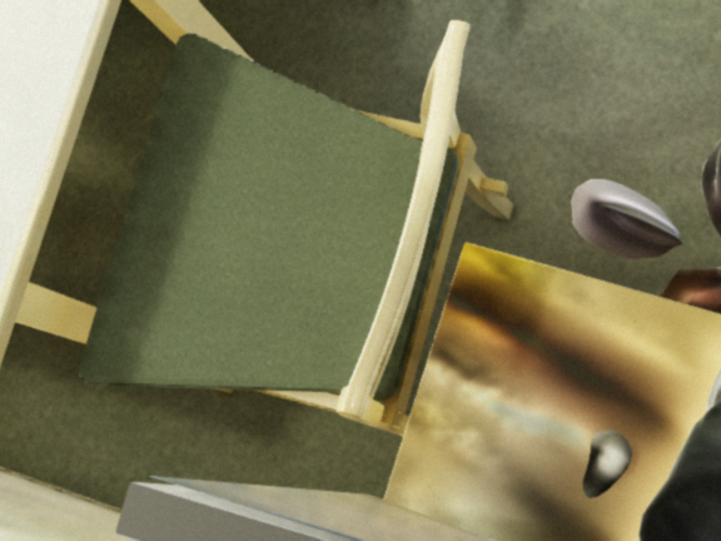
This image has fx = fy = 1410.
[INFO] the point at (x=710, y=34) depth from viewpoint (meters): 2.29
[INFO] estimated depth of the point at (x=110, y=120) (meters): 2.50
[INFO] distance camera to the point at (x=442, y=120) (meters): 1.43
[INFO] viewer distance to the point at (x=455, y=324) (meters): 1.58
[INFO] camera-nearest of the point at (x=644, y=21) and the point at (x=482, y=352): point at (x=482, y=352)
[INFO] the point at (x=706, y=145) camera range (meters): 2.26
